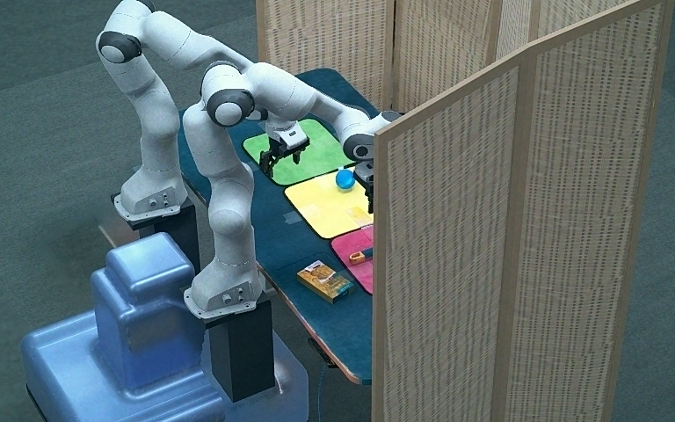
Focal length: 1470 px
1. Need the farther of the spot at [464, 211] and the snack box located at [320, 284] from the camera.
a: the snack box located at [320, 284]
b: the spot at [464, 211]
a
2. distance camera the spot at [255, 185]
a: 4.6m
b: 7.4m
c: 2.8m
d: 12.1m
a
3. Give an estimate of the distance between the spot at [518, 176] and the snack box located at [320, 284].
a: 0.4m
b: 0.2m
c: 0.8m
c
